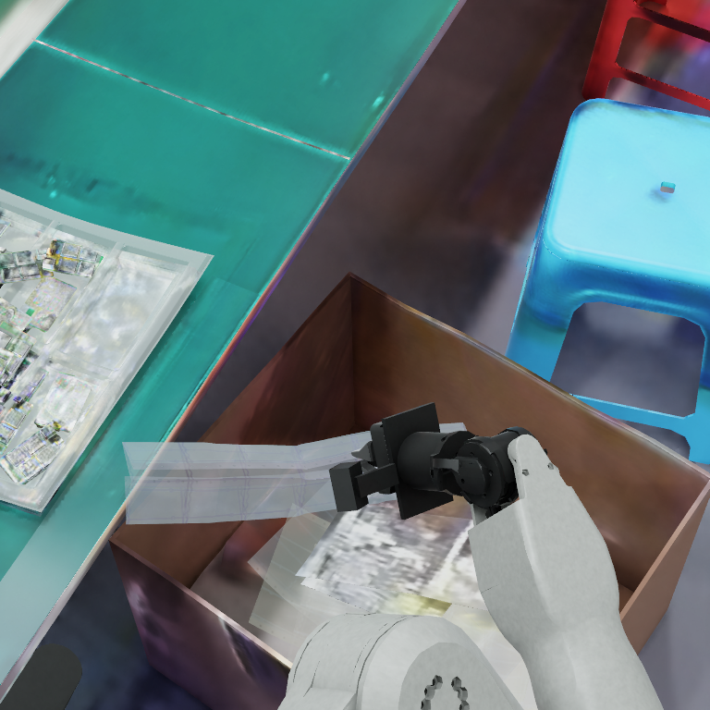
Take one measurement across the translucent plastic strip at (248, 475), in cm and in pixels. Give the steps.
Physical span ≈ 7.8 cm
Endpoints: (247, 444), (250, 520)
Span in the image = √((250 − 247)² + (520 − 444)²) = 76 px
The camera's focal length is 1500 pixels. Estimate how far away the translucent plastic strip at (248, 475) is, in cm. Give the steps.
Distance from the camera = focal length × physical span / span in the image = 1500 × 7.8 / 76 = 153.9 cm
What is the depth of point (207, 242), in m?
1.681
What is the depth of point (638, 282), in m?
2.057
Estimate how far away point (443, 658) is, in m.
1.011
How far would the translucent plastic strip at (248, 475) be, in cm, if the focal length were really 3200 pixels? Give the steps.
Distance from the camera = focal length × physical span / span in the image = 3200 × 7.8 / 76 = 328.4 cm
